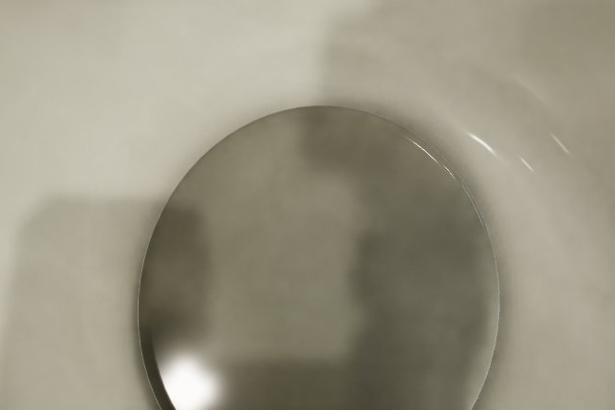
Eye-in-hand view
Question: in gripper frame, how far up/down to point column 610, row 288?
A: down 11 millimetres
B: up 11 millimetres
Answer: A: down 11 millimetres

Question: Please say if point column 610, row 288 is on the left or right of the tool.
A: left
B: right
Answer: B: right

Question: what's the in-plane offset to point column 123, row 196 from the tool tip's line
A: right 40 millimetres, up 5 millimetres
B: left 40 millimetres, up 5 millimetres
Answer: B: left 40 millimetres, up 5 millimetres

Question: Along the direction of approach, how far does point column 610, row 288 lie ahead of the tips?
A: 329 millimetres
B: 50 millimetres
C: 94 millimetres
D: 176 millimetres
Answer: B: 50 millimetres

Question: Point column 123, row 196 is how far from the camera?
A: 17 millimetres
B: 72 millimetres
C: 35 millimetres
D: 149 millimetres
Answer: D: 149 millimetres

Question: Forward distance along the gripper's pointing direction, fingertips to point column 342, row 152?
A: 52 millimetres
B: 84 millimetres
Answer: A: 52 millimetres

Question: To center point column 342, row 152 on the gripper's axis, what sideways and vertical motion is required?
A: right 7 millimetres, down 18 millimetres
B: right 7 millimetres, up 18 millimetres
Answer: B: right 7 millimetres, up 18 millimetres

